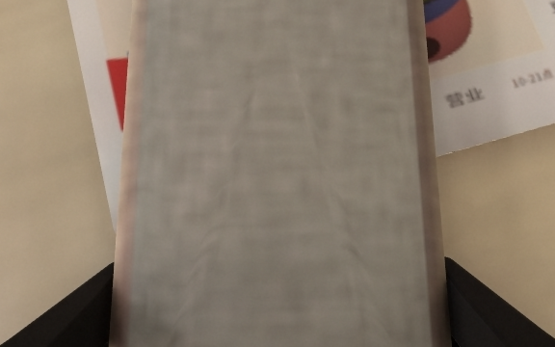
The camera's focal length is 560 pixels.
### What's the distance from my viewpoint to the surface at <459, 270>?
10.0cm

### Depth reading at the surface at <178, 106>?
10.3cm

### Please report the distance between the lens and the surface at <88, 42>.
17.0cm

